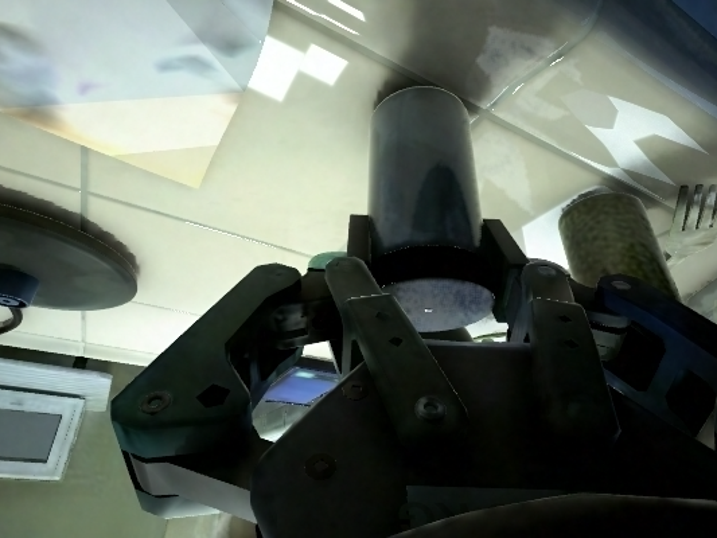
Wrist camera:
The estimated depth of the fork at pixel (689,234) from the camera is 24.1 cm.
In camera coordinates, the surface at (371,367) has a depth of 8.6 cm.
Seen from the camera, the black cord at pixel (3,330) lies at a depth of 42.8 cm.
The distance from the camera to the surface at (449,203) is 14.4 cm.
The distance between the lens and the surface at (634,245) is 21.2 cm.
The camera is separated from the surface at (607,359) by 12.3 cm.
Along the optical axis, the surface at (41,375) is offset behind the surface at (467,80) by 130.6 cm.
